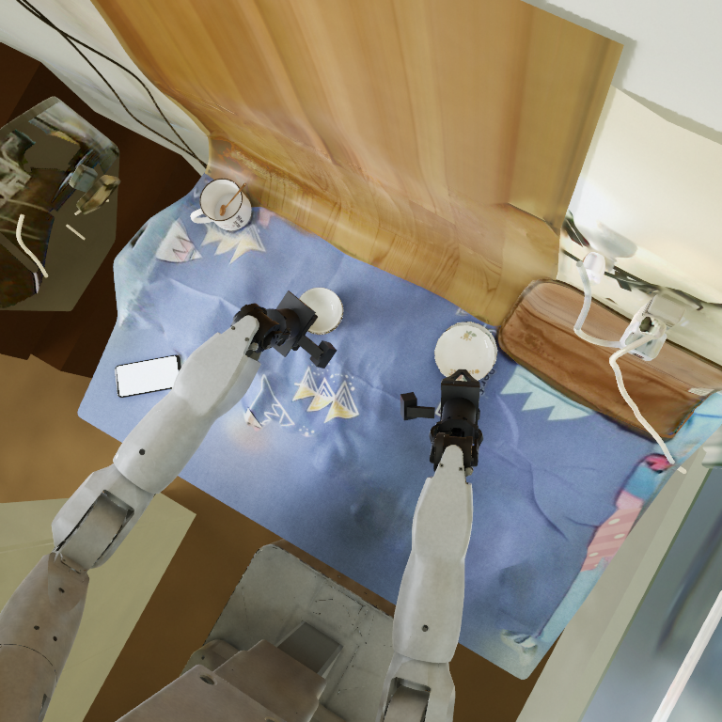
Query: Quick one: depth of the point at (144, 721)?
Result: roughly 3.3 feet
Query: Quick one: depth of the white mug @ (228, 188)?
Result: roughly 5.4 feet
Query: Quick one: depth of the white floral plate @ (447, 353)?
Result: roughly 5.1 feet
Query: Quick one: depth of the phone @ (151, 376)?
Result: roughly 5.4 feet
